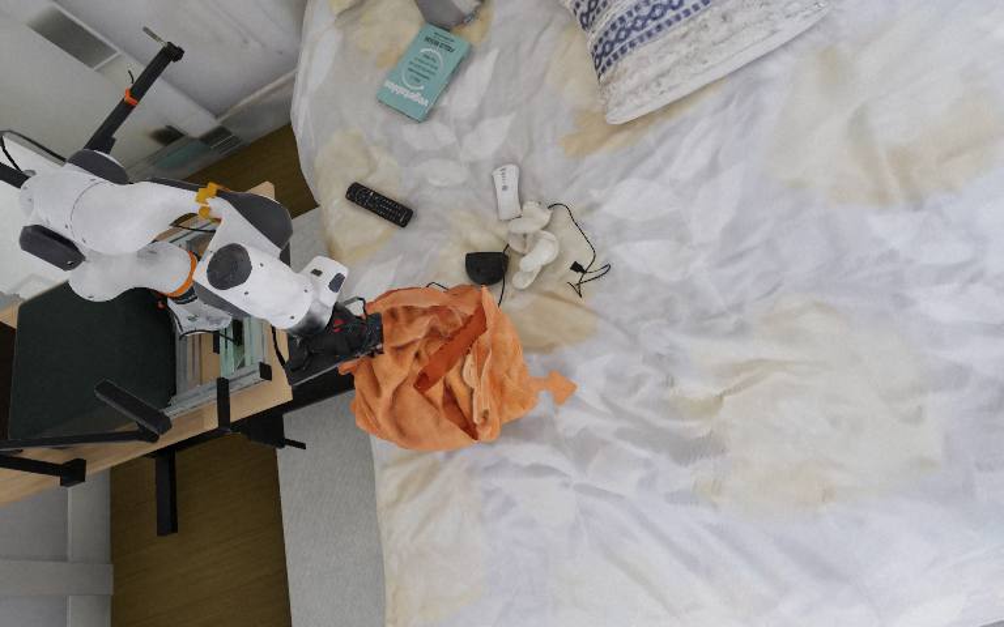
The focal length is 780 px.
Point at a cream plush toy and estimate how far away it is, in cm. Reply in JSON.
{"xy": [532, 214], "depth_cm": 169.5}
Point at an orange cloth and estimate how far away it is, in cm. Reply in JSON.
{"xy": [400, 409], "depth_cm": 136.3}
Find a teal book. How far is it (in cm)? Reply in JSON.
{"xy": [422, 72], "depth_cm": 200.2}
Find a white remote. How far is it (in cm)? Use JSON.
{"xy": [511, 209], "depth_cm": 176.1}
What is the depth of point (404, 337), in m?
1.359
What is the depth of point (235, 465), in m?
2.737
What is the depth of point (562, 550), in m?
1.457
